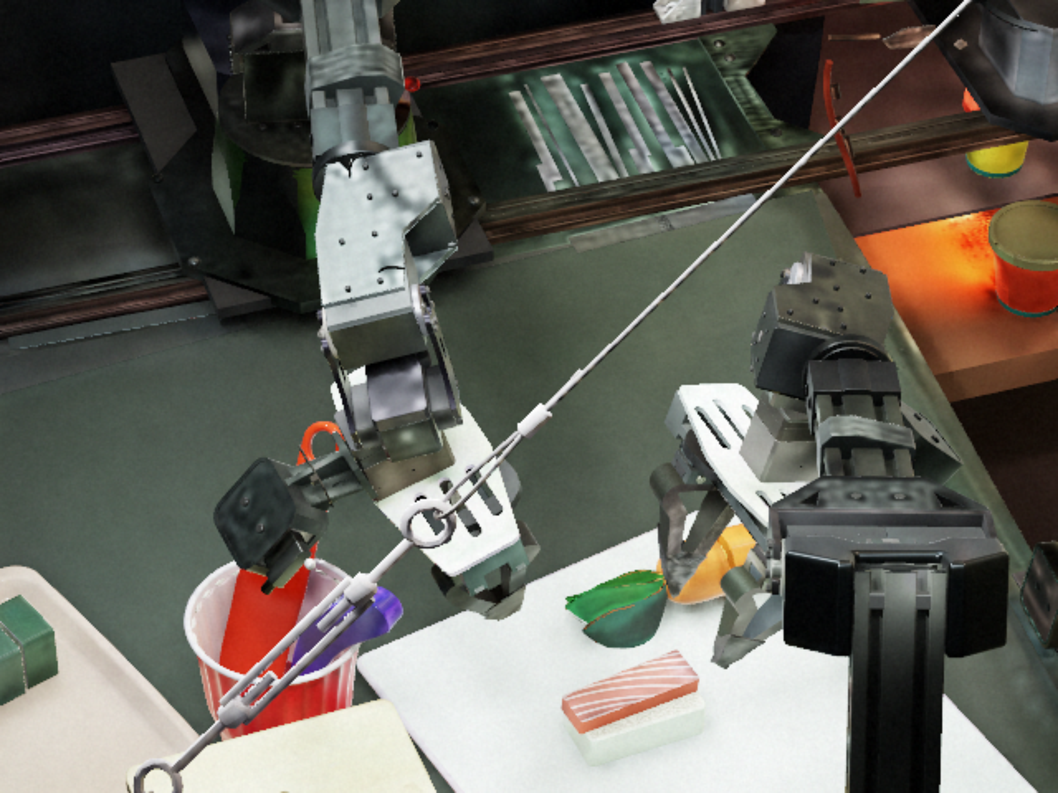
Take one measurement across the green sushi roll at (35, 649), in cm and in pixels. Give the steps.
Real size ~ 5.0 cm
Edges: (14, 598), (48, 678)
Apparent size = sqrt((48 - 14)**2 + (678 - 598)**2) = 87 px
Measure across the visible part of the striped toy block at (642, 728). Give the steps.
Real size ~ 7.5 cm
Edges: (573, 741), (704, 718)
Apparent size = sqrt((704 - 573)**2 + (741 - 718)**2) = 133 px
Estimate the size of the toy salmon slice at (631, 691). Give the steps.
Real size ~ 7.8 cm
Edges: (567, 717), (692, 667)
Apparent size = sqrt((692 - 567)**2 + (717 - 667)**2) = 135 px
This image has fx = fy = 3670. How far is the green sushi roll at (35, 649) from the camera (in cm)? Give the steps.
Distance = focal length * real size / apparent size = 3670 * 5.0 / 87 = 210.9 cm
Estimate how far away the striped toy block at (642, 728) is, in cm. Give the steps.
Distance = focal length * real size / apparent size = 3670 * 7.5 / 133 = 207.0 cm
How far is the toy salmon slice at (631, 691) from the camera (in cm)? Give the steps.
Distance = focal length * real size / apparent size = 3670 * 7.8 / 135 = 212.0 cm
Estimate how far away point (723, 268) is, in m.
2.386
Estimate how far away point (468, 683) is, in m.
2.099
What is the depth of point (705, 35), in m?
2.572
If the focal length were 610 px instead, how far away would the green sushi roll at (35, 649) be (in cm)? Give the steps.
Distance = focal length * real size / apparent size = 610 * 5.0 / 87 = 35.1 cm
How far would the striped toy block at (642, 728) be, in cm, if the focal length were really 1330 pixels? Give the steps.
Distance = focal length * real size / apparent size = 1330 * 7.5 / 133 = 75.0 cm
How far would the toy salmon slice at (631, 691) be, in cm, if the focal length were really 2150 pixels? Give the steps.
Distance = focal length * real size / apparent size = 2150 * 7.8 / 135 = 124.2 cm
